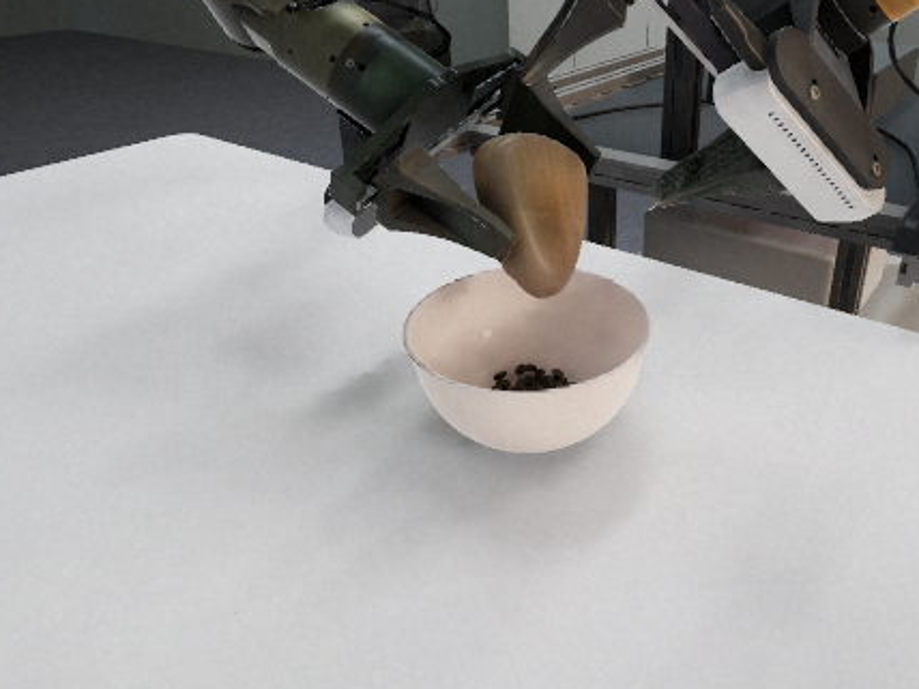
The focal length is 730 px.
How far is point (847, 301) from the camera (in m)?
0.836
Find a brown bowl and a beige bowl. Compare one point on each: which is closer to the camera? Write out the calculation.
Brown bowl: at (544, 177), depth ~ 41.2 cm
Beige bowl: at (580, 323), depth ~ 49.6 cm
Comparison: 41.2 < 49.6
Answer: brown bowl
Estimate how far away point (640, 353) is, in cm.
39.9
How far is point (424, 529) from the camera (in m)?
0.382
